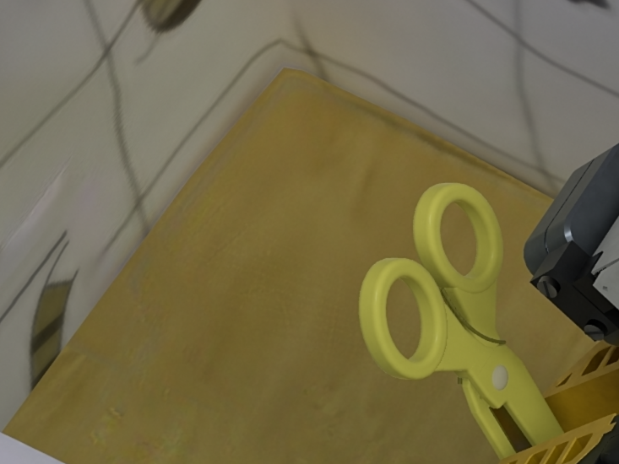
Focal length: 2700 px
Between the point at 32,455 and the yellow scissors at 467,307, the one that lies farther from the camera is the yellow scissors at 467,307.
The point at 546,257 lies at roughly 72.6 cm from the camera.
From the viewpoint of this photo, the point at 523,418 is 81.4 cm away.
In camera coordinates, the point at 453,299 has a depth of 79.3 cm.
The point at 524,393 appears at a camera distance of 81.4 cm.
